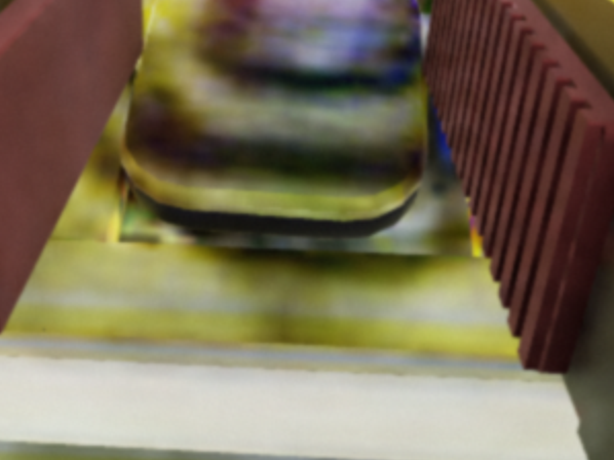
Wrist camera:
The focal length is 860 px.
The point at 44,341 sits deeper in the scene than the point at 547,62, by 3.6 cm.
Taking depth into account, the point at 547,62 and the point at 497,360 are 4.6 cm apart.
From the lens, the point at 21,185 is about 7.0 cm away.
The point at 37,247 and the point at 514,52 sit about 4.6 cm from each other.
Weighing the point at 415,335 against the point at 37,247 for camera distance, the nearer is the point at 37,247.
